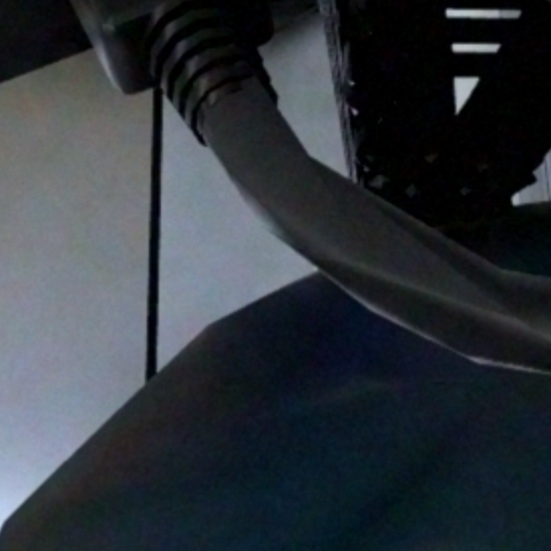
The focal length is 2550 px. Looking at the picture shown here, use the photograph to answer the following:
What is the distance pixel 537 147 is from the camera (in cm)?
32.0

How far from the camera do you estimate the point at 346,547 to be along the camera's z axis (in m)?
0.276

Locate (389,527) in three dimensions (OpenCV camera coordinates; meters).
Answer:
(0.012, 0.027, 0.274)

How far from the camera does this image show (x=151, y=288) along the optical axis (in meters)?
0.567

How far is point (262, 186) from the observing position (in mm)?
180

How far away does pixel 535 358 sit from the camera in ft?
0.536

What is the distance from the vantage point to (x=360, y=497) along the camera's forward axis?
0.278m

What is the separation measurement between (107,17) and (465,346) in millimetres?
43

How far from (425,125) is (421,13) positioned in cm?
1.6

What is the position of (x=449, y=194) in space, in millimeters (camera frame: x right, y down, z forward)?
(22, -10, 320)

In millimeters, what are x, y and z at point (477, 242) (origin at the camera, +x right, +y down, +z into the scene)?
(25, -4, 317)

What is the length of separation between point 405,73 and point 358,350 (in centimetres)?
3.4

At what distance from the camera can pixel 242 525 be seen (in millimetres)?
278

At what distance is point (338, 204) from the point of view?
176 mm

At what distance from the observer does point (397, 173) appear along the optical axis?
314 mm
